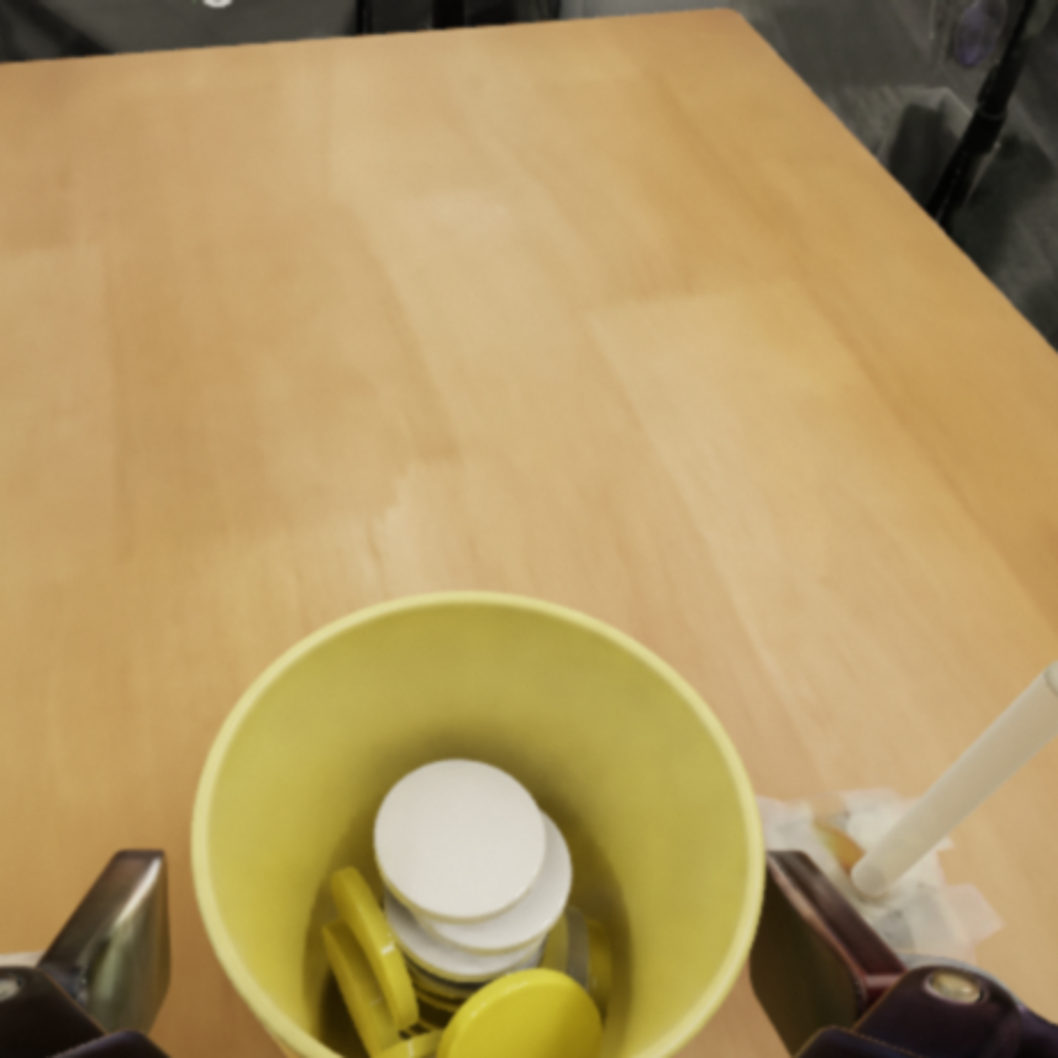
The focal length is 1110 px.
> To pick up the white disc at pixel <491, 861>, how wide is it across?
A grasp on the white disc at pixel <491, 861> requires a jaw opening of about 2.8 cm.
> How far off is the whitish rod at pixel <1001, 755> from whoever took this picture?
Along the camera's viewing axis, the whitish rod at pixel <1001, 755> is 17.5 cm out.
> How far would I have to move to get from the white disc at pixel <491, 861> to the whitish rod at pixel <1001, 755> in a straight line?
The real-world distance between the white disc at pixel <491, 861> and the whitish rod at pixel <1001, 755> is approximately 8.3 cm.
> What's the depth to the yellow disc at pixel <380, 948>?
The depth of the yellow disc at pixel <380, 948> is 18.0 cm.
